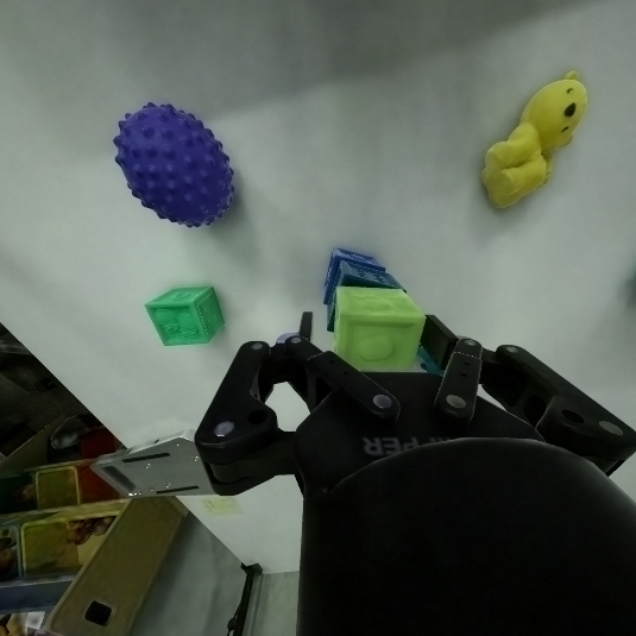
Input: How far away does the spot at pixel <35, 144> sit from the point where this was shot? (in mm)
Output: Looks like 261 millimeters.
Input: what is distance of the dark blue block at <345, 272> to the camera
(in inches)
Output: Around 7.4 inches.
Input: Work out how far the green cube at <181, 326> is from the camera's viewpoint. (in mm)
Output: About 275 millimeters from the camera.
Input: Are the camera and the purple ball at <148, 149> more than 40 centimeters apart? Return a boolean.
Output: False
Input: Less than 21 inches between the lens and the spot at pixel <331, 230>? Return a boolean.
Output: True
